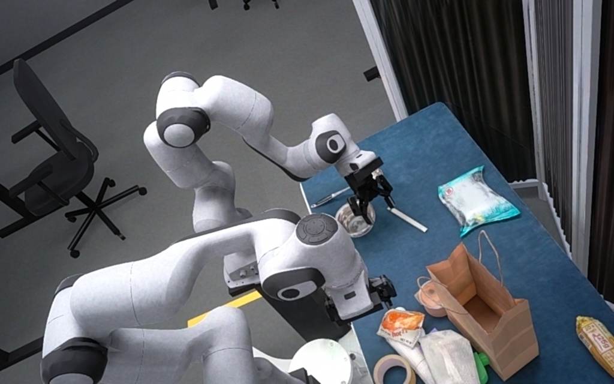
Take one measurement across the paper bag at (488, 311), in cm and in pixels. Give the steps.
Real size ≈ 31.5 cm
Opposite edges: (449, 256), (525, 364)
Size in pixels = √((525 - 449)² + (364 - 256)²) = 132 px
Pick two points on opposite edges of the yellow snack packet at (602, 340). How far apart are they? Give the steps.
Real size ≈ 6.0 cm
Opposite edges: (590, 351), (611, 334)
Size in pixels = √((611 - 590)² + (351 - 334)²) = 27 px
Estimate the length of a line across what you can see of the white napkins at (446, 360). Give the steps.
Real size ≈ 11.3 cm
Opposite edges: (428, 366), (472, 353)
Size in pixels = √((472 - 428)² + (366 - 353)²) = 46 px
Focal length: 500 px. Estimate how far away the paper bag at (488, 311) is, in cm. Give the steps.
Depth = focal length × real size / size in pixels = 500 × 31.5 / 132 = 119.3 cm
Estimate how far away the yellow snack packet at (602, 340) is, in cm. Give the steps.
Depth = focal length × real size / size in pixels = 500 × 6.0 / 27 = 111.1 cm
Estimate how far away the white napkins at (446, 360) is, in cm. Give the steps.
Depth = focal length × real size / size in pixels = 500 × 11.3 / 46 = 122.8 cm
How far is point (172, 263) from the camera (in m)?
0.85
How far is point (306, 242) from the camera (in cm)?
82.0
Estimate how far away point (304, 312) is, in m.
1.83
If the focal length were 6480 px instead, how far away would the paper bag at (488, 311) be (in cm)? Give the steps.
Depth = focal length × real size / size in pixels = 6480 × 31.5 / 132 = 1546.4 cm
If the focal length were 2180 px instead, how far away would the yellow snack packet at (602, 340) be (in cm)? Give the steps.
Depth = focal length × real size / size in pixels = 2180 × 6.0 / 27 = 484.4 cm
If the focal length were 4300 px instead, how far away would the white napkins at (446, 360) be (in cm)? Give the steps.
Depth = focal length × real size / size in pixels = 4300 × 11.3 / 46 = 1056.3 cm
